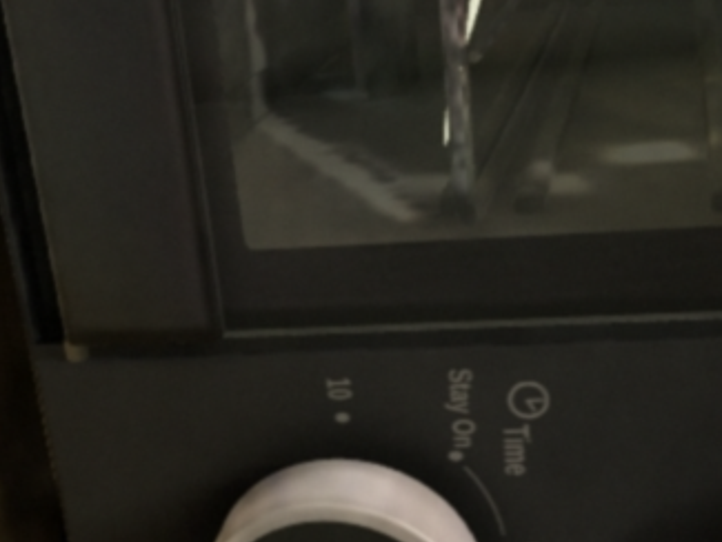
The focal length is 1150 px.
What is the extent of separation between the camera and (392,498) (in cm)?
16.3

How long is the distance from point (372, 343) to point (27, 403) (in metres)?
0.082

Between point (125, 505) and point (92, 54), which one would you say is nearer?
point (92, 54)

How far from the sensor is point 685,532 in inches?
6.88

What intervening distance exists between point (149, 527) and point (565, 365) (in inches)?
2.81

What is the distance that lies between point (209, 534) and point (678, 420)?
0.074 m

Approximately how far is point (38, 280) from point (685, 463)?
10.1cm

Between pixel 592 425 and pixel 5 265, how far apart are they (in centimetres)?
10.9

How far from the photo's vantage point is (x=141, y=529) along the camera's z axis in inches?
7.33

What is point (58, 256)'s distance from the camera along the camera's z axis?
0.553 feet

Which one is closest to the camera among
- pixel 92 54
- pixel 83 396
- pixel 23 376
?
pixel 92 54

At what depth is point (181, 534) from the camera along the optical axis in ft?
0.609

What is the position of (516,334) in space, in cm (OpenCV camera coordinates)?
(2.2, 0.9, 16.7)

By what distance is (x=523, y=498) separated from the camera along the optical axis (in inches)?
6.92

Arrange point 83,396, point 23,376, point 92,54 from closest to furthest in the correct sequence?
point 92,54, point 83,396, point 23,376

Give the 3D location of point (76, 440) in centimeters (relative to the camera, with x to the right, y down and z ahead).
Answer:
(-4.4, 2.7, 18.1)

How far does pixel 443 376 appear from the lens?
17.0 cm

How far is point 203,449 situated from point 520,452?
0.159ft

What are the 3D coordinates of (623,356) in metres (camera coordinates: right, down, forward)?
(0.037, 0.012, 0.165)

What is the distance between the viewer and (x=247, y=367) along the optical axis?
173 mm

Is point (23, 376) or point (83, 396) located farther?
point (23, 376)

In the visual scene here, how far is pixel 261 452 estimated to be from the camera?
178 millimetres
